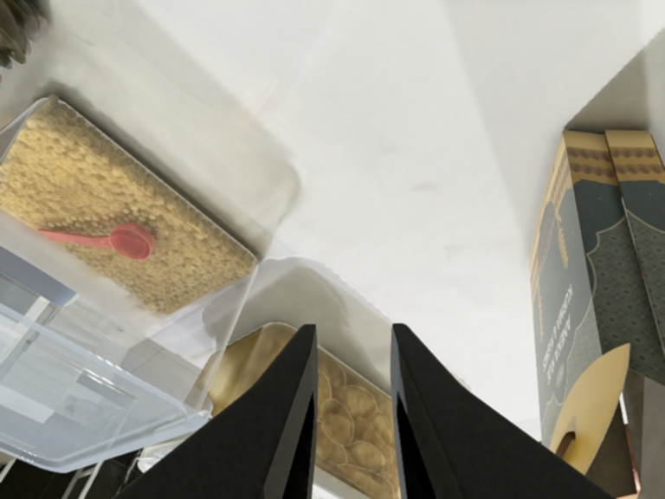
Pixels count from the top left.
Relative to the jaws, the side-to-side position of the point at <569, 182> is 0.114 metres right.
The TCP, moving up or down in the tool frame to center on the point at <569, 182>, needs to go 0.027 metres down.
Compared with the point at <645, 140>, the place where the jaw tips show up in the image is lower.
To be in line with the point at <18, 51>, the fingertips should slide 0.194 metres left.
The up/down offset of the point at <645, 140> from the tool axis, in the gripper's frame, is 0.013 metres down.
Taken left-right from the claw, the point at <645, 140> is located 0.160 metres right.
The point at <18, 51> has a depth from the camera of 0.303 metres.
